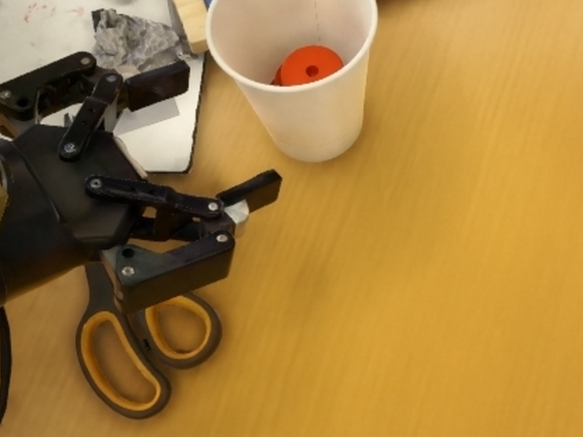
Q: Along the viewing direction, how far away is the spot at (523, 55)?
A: About 21.7 inches from the camera.
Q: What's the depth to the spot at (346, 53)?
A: Its depth is about 20.7 inches.
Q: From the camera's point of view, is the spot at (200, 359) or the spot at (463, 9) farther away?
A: The spot at (463, 9), by depth.
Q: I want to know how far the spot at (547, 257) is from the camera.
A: Maybe 19.5 inches.
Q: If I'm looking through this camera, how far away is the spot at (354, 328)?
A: The spot at (354, 328) sits about 19.6 inches away.
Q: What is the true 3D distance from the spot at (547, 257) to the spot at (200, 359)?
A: Just about 8.0 inches.
